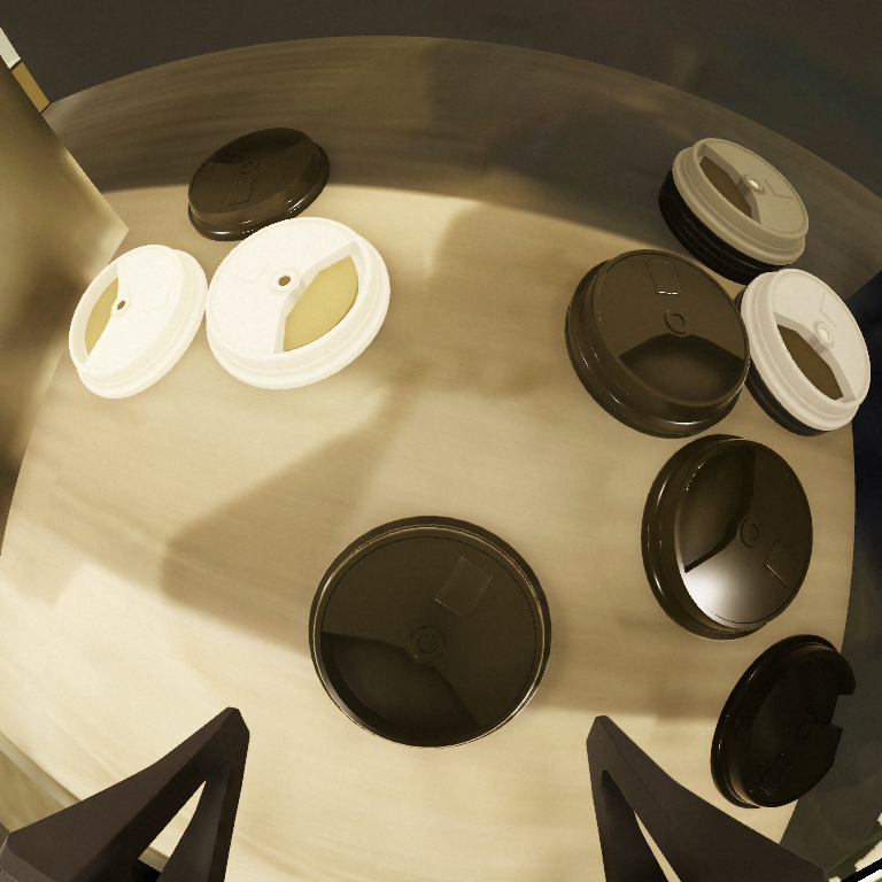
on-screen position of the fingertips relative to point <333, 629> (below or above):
Below
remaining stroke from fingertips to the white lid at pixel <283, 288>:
124 mm
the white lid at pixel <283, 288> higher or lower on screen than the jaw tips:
Higher
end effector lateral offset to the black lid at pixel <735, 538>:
Right: 127 mm
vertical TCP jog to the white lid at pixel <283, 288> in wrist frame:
Up: 113 mm
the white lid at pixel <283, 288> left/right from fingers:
Left: 63 mm
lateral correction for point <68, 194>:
Left
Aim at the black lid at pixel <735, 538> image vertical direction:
Up
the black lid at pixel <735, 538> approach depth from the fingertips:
60 mm
